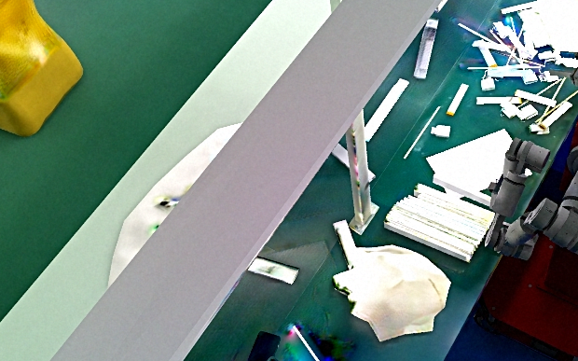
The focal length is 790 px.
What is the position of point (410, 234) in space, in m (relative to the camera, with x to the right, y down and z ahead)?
(0.361, 0.161, 2.338)

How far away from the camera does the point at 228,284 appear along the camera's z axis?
36.67 inches

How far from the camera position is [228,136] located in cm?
195.8

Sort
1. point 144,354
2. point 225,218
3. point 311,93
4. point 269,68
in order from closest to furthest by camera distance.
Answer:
point 144,354 < point 225,218 < point 311,93 < point 269,68

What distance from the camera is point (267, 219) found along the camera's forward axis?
965mm

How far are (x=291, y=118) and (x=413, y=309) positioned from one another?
4.241 ft

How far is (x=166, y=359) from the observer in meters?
0.879

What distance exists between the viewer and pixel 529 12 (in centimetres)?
276.8

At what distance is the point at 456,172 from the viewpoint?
2466 millimetres

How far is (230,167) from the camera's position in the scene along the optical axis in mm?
1017

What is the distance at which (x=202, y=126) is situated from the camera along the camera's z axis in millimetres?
2032

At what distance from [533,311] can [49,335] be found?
1.640m

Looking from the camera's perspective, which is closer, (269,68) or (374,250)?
(269,68)

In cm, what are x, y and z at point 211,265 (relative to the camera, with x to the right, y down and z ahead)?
(-9.2, 10.1, 93.9)

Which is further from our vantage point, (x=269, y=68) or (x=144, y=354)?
(x=269, y=68)

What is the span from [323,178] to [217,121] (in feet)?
1.955

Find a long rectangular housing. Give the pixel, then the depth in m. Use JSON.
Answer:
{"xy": [487, 201], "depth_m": 2.337}

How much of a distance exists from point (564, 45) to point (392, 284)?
1.069 m
